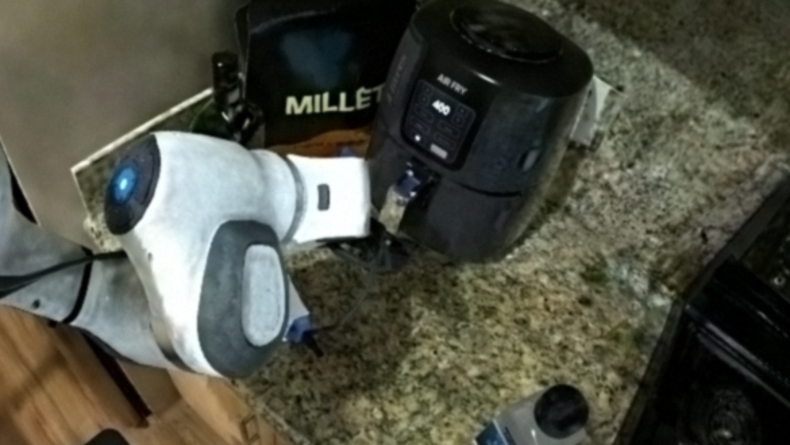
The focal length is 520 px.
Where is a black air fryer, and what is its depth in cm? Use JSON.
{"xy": [494, 129], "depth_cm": 59.1}
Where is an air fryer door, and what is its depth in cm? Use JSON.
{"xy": [432, 206], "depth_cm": 70.4}
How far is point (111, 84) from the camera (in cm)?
61.1
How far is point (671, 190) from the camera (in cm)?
75.0
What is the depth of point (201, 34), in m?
0.698
